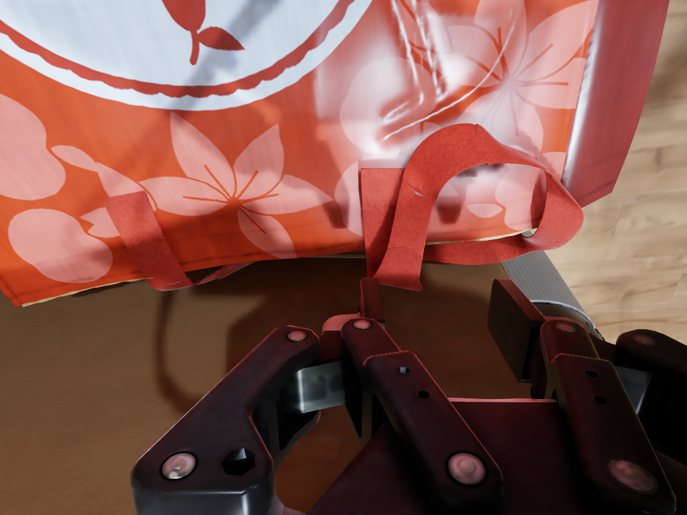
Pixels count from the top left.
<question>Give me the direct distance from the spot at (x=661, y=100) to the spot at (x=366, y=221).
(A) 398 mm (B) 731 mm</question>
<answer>(B)</answer>
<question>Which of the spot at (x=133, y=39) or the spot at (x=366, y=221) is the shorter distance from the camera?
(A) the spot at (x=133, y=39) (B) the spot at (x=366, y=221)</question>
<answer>(A)</answer>
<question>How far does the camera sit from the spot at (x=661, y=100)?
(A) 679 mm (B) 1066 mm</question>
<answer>(A)</answer>
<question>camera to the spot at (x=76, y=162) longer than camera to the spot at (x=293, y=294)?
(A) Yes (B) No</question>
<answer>(B)</answer>
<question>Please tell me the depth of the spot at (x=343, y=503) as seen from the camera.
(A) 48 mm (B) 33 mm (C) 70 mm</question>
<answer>(C)</answer>
